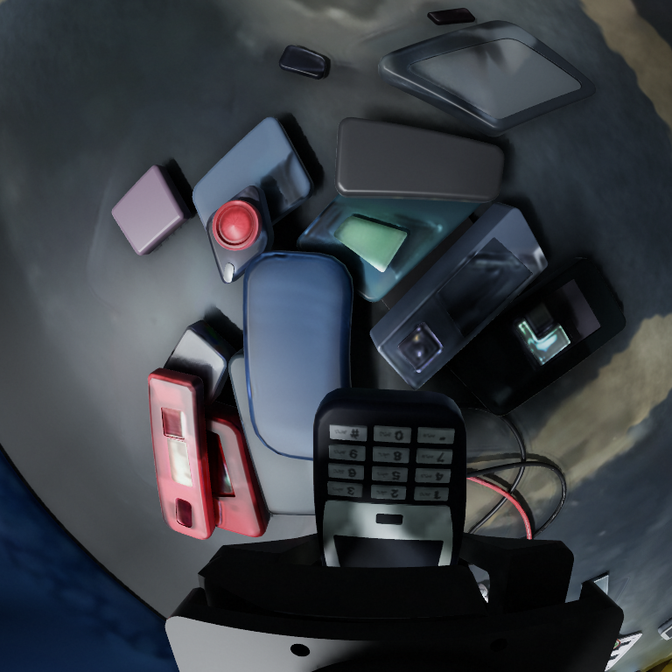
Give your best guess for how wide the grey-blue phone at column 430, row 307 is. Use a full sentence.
The real width of the grey-blue phone at column 430, row 307 is roughly 4.3 centimeters.

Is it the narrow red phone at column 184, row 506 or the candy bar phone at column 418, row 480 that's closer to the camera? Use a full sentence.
Depth-wise, of the narrow red phone at column 184, row 506 and the candy bar phone at column 418, row 480, the nearer is the candy bar phone.

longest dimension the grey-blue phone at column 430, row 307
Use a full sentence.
The actual length of the grey-blue phone at column 430, row 307 is close to 10.1 centimeters.

